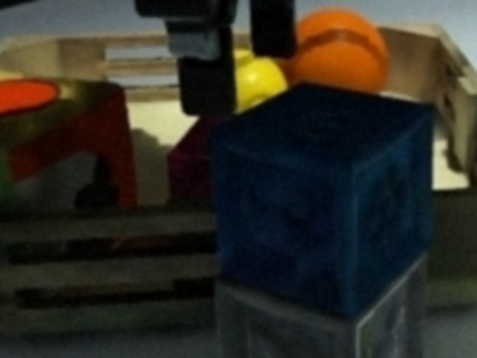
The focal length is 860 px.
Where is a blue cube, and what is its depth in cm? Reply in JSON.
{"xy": [338, 186], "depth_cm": 25.4}
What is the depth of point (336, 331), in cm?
27.3
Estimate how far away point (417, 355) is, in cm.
32.1
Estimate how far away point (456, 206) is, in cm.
34.8
